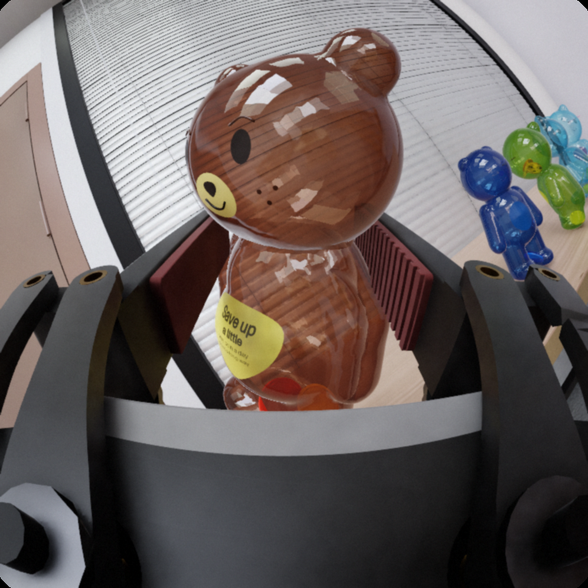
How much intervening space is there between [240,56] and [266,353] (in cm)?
83.1

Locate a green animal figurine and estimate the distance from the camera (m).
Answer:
(531, 147), 0.241 m

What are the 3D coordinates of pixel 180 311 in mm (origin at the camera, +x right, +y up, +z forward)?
(-28, -4, 65)

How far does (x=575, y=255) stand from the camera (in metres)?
0.206

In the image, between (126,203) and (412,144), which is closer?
(126,203)

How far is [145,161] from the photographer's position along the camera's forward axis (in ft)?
1.750

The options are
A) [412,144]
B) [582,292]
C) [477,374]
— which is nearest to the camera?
[477,374]

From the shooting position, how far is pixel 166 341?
0.063m

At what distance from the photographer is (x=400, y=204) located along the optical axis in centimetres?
59.4

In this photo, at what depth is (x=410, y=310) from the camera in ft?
0.200

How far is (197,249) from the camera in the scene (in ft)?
0.257

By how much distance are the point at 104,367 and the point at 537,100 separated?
1565mm

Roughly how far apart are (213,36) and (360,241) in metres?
0.911

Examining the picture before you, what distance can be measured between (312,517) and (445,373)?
0.044 meters

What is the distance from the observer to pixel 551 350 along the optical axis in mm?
157

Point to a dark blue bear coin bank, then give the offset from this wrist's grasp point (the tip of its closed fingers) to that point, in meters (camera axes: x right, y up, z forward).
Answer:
[517, 212], offset (0.250, 0.061, 0.113)

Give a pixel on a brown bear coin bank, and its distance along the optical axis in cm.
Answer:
[318,189], 6.5 cm

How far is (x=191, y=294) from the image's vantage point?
73 millimetres

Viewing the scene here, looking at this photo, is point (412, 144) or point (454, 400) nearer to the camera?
point (454, 400)

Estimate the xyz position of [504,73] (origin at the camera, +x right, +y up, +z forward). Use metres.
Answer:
(0.912, 0.958, 0.702)
